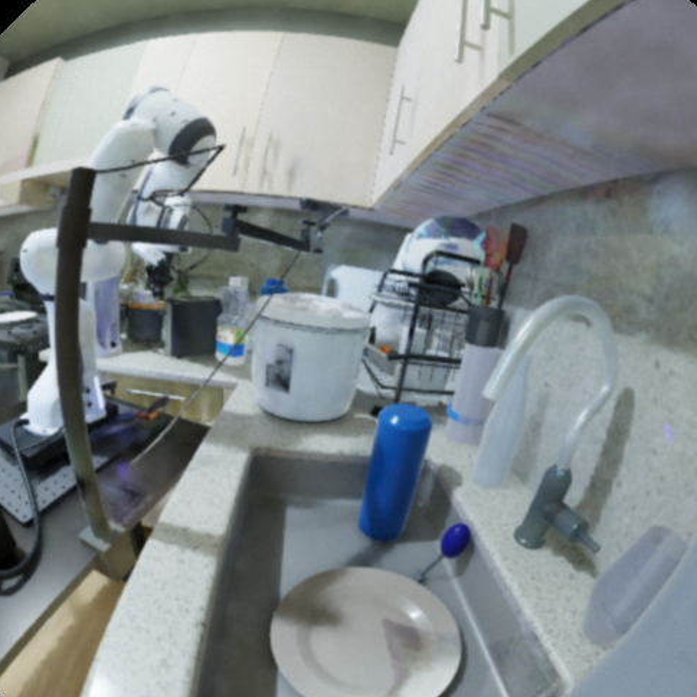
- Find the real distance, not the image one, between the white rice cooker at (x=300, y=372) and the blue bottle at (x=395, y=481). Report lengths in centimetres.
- 29.0 cm
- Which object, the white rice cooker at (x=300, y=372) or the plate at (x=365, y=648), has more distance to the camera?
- the white rice cooker
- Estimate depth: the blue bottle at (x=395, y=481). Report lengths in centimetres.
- 51.8 cm
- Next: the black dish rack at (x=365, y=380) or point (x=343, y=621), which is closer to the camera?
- point (x=343, y=621)
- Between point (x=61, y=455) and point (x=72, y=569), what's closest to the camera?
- point (x=72, y=569)
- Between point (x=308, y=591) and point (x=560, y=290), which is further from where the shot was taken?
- point (x=560, y=290)
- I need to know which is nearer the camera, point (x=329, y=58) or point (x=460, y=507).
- point (x=460, y=507)
